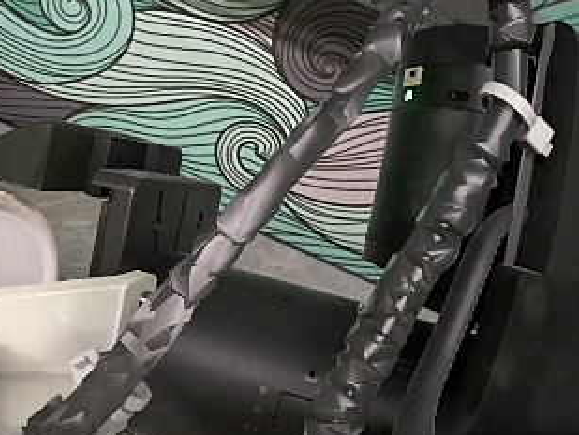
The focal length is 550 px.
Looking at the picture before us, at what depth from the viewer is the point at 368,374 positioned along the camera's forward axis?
0.290ft

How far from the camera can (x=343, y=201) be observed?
0.710m

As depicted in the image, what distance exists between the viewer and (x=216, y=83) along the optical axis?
65.5 centimetres

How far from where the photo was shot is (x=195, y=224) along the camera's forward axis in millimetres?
169

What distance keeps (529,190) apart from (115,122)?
0.662 metres

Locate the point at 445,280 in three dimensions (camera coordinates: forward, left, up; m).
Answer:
(0.116, -0.034, -0.013)

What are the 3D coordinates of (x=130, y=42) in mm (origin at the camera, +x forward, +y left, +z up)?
(637, 192, 221)

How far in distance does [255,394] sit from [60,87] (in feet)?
2.171

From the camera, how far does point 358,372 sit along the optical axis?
0.088 meters

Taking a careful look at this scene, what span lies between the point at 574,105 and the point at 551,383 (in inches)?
2.07

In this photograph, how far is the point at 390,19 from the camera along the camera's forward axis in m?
0.087

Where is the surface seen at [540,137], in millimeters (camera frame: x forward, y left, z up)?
(95, -48, 14)

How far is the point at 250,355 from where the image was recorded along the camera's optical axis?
12.8 centimetres

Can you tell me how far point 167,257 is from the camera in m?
0.151

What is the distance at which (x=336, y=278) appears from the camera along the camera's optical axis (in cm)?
68.8

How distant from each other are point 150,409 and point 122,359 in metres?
0.060
